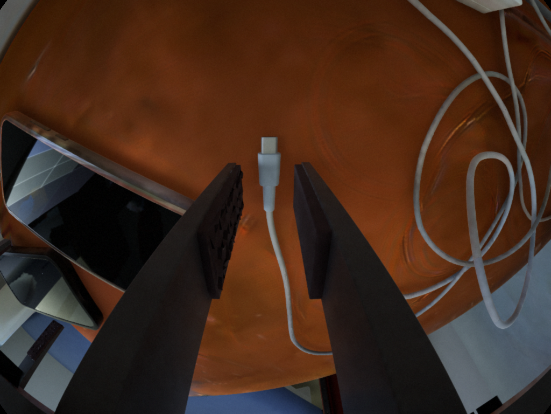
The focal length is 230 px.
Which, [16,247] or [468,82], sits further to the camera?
[16,247]

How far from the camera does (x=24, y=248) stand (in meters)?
0.115

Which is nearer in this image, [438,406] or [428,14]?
[438,406]

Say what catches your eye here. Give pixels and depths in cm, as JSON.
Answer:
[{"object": "black phone", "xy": [48, 269], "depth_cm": 11.5}, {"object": "charging cable plug", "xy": [265, 168], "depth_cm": 9.7}, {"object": "white charging cable", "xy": [478, 259], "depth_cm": 6.5}]

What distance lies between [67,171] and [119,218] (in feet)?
0.134

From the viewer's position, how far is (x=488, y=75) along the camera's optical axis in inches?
3.03

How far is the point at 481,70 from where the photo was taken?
7.5 centimetres

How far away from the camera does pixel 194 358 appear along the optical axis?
0.036 metres

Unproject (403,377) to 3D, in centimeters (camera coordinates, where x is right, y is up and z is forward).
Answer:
(1.3, -1.7, 1.7)

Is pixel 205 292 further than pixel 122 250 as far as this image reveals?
No

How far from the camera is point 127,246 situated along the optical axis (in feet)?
0.344

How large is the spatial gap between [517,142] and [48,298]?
37.8cm

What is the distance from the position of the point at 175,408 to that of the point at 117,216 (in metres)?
0.100

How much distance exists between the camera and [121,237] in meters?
0.103

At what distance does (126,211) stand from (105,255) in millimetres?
39

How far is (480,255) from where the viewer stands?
0.215 ft

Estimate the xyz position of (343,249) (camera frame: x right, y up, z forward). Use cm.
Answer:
(1.2, -0.7, 3.8)

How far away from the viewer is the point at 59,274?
0.116m
